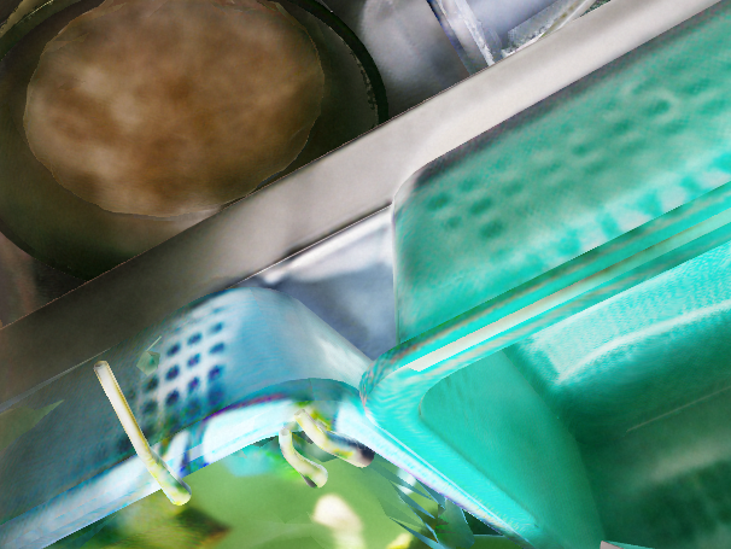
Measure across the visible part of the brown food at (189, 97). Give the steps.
Real size ≈ 20.6 cm
Edges: (24, 112), (323, 86)
Apparent size = √((323 − 24)² + (112 − 86)²) = 300 px
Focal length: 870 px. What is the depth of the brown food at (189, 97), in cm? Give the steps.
Depth = focal length × real size / apparent size = 870 × 20.6 / 300 = 59.7 cm
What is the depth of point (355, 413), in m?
0.28
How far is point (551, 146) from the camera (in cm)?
29.5
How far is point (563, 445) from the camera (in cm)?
50.2
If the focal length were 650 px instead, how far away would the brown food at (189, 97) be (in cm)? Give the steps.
Depth = focal length × real size / apparent size = 650 × 20.6 / 300 = 44.6 cm
